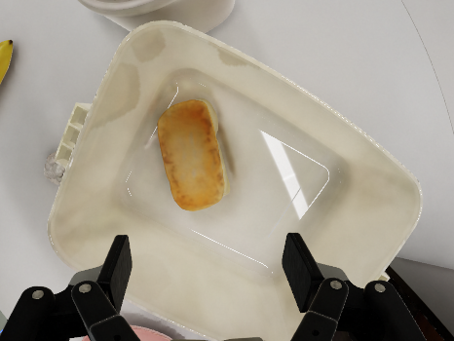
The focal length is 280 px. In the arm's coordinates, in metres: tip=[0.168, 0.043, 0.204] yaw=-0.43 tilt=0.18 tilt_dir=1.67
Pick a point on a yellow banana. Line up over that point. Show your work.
Yellow banana: at (1, 64)
Where the gripper would land: (213, 185)
Gap right in the image ≈ -0.262 m
Gap up in the image ≈ 0.144 m
Image right, in the arm's axes = (cos(yaw), sin(yaw)) = (cos(-0.43), sin(-0.43)) = (0.909, -0.417)
Image up, in the arm's axes = (-sin(yaw), cos(yaw)) = (0.417, 0.909)
Move = gap right · image right + gap up · image up = -0.262 · (0.909, -0.417) + 0.144 · (0.417, 0.909) = (-0.178, 0.240) m
Target = tip + move = (0.168, 0.043) + (-0.178, 0.240) = (-0.010, 0.283) m
Length of the move = √((-0.178)² + 0.240²) = 0.299 m
Lined up before the move (within 0.02 m)? 0.299 ≥ 0.02, so no
